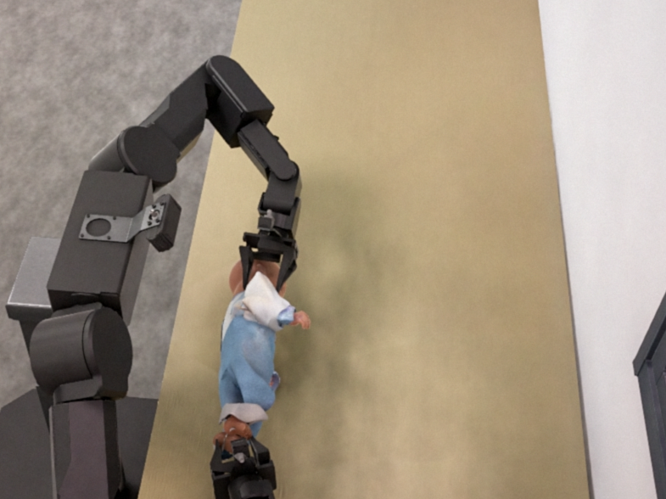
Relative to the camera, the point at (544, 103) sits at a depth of 2.6 m.
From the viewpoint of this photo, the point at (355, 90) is 2.6 m away.
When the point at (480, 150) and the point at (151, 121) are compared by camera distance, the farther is the point at (480, 150).
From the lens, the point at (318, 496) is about 1.8 m away.
